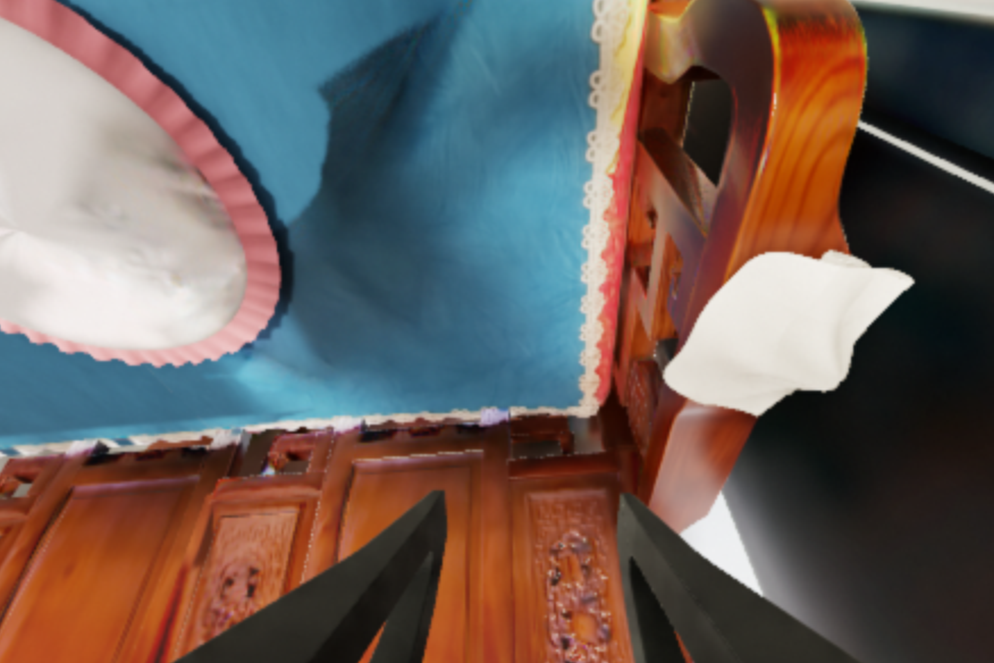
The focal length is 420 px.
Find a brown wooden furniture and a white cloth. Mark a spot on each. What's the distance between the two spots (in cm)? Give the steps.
Brown wooden furniture: pixel (793, 162), depth ≈ 20.6 cm
White cloth: pixel (743, 334), depth ≈ 25.4 cm
Gap across the image ≈ 8.3 cm
Depth gap = 25.4 − 20.6 = 4.8 cm
Straight-line distance = √(gap across the image² + depth gap²) = √(8.3² + 4.8²) = 9.6 cm
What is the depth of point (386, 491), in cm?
63.7
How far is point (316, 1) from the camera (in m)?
0.339
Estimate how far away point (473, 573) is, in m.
0.573
